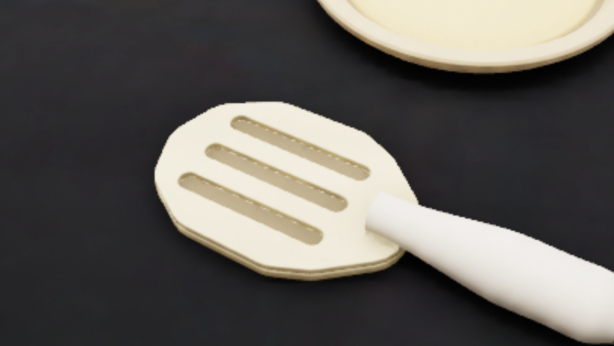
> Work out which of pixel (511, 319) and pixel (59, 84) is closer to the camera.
pixel (511, 319)
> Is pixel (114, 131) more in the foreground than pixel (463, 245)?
nope
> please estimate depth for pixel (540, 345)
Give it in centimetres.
29.2 cm
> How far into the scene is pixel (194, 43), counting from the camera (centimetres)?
38.3 cm
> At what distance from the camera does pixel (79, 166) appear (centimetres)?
34.2 cm
